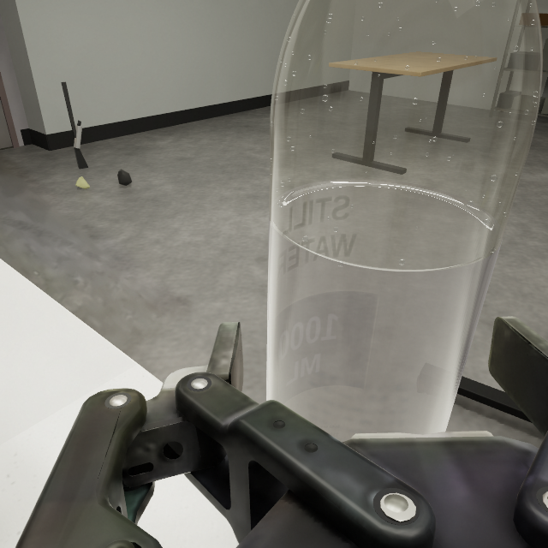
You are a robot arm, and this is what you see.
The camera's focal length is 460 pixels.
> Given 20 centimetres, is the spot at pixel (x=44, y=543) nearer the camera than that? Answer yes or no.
yes
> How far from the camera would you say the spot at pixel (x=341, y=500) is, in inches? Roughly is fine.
roughly 3 inches
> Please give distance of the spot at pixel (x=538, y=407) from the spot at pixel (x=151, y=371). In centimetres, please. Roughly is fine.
roughly 159 centimetres
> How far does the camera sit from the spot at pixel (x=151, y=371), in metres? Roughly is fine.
roughly 1.61 metres
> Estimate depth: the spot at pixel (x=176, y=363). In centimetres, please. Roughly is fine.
roughly 165 centimetres
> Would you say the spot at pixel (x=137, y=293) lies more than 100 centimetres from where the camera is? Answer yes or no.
yes
